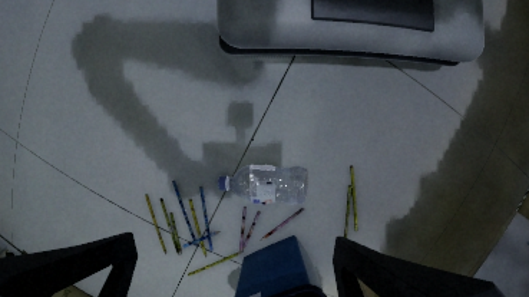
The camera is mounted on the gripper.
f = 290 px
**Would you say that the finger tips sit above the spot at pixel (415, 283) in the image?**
Yes.

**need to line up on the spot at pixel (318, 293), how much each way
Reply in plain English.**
11.7 cm to the right and 29.8 cm down in the tool frame.

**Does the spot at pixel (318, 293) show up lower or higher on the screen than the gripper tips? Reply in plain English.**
In the picture, the spot at pixel (318, 293) appears lower than the gripper tips.

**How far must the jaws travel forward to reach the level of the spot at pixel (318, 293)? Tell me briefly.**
The spot at pixel (318, 293) is 26.8 cm ahead.

